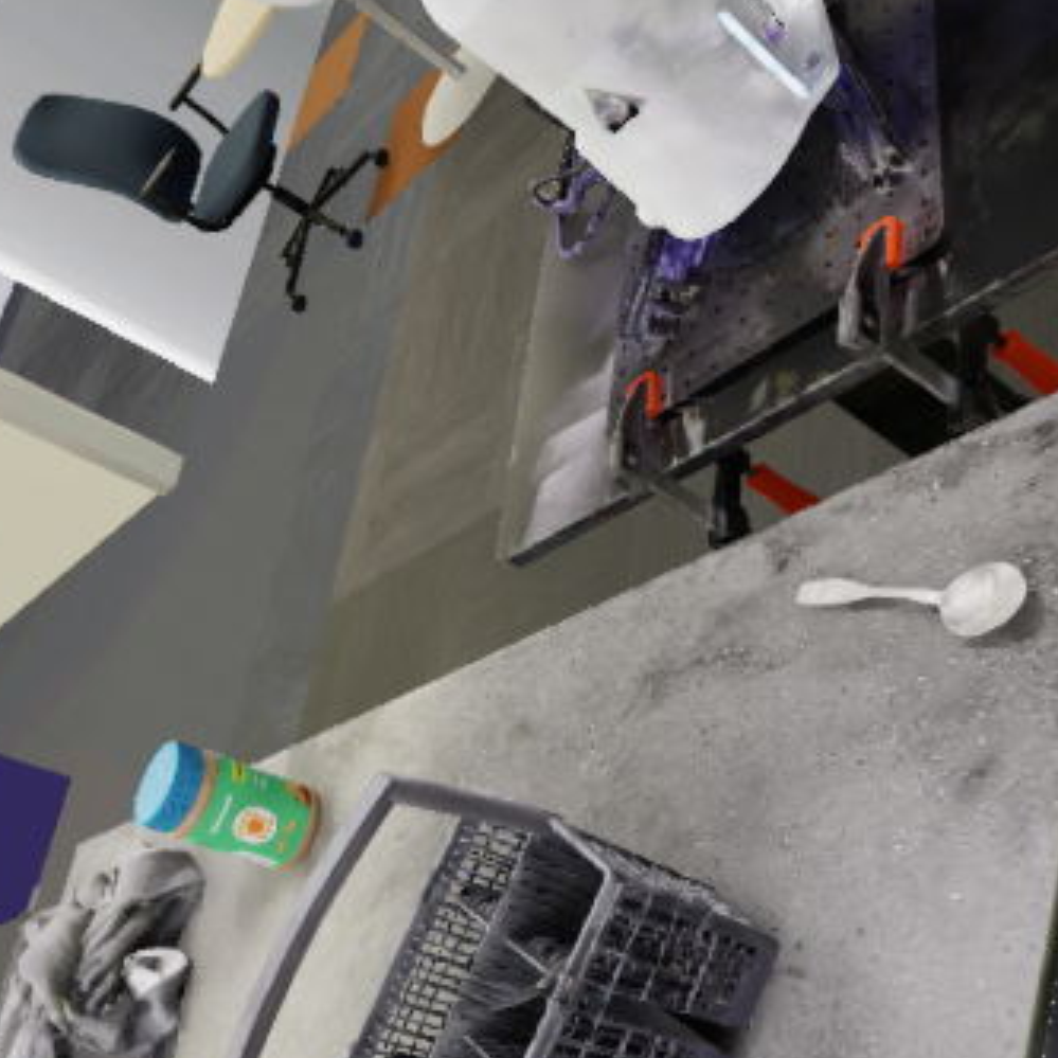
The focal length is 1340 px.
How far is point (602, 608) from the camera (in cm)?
92.6
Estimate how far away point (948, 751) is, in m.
0.647
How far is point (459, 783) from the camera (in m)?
0.977
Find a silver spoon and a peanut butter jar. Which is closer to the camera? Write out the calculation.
Silver spoon: pixel (970, 595), depth ≈ 67.2 cm
Peanut butter jar: pixel (249, 821), depth ≈ 107.5 cm
Comparison: 67.2 < 107.5
Closer: silver spoon
